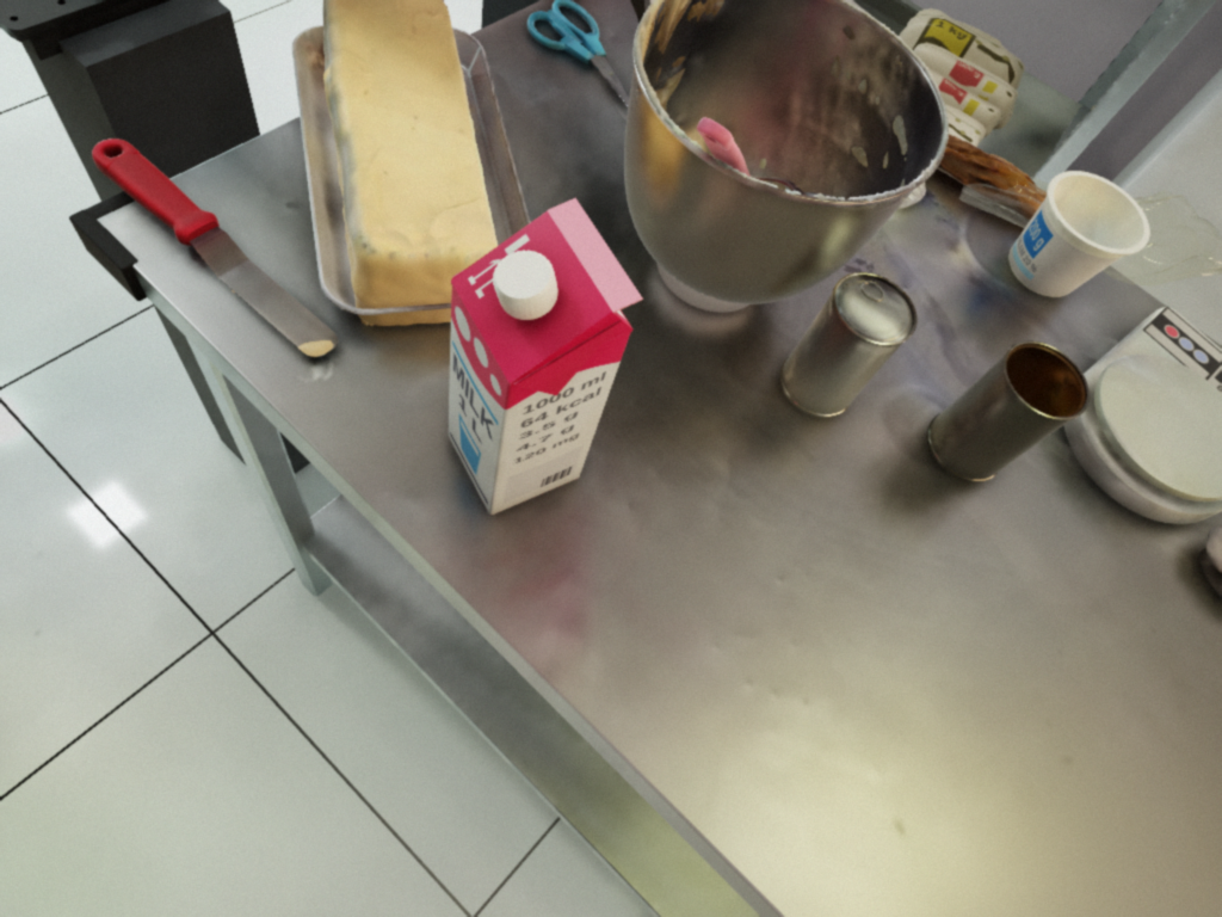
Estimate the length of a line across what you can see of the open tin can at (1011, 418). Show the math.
Physical size ≈ 6.3 cm
Edges: (976, 380), (1035, 444)
Size in the image = √((1035 − 976)² + (444 − 380)²) = 87 px
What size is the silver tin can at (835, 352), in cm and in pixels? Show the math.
Physical size ≈ 12.1 cm
Edges: (791, 403), (896, 284)
Size in the image = √((896 − 791)² + (403 − 284)²) = 159 px
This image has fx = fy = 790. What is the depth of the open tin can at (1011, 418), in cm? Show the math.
Distance from the camera = focal length × physical size / size in the image = 790 × 6.3 / 87 = 57.2 cm
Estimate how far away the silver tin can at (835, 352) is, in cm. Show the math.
Distance from the camera = focal length × physical size / size in the image = 790 × 12.1 / 159 = 60.1 cm
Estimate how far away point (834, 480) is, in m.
0.62
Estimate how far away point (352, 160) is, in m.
0.57
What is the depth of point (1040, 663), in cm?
58.0
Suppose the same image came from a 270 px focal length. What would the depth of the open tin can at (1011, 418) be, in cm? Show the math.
Distance from the camera = focal length × physical size / size in the image = 270 × 6.3 / 87 = 19.6 cm
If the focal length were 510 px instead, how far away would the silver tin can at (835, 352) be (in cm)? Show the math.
Distance from the camera = focal length × physical size / size in the image = 510 × 12.1 / 159 = 38.8 cm
